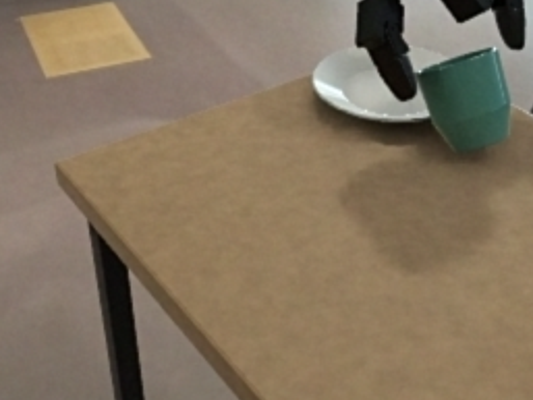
Operator: Can I get the width of the cup?
1: 37.9 cm
2: 20.4 cm
3: 11.0 cm
4: 5.9 cm
Robot: 4
